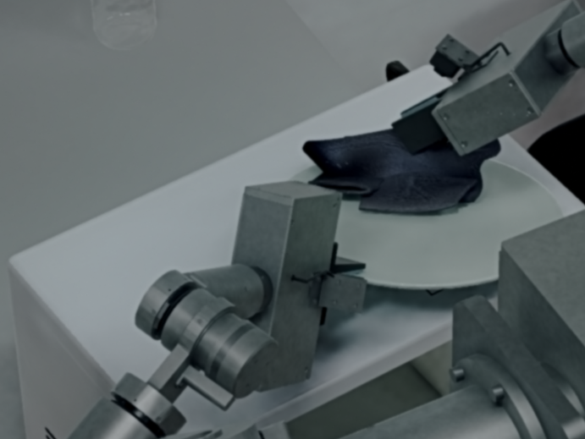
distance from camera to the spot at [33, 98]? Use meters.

Along the camera's viewing axis, the spot at [33, 98] is 3.28m out.

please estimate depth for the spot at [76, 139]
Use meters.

Looking through the camera, the spot at [76, 139] is about 3.23m away.

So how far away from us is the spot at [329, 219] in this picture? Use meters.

The spot at [329, 219] sits 2.54m from the camera.

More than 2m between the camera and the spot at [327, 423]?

Yep.

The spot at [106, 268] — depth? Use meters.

The camera sees the spot at [106, 268] at a depth of 2.73m.

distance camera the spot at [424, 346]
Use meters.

From the viewpoint of this photo, the spot at [424, 346] is 2.68m away.

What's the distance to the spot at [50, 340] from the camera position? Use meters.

The range from the camera to the spot at [50, 340] is 2.72m.

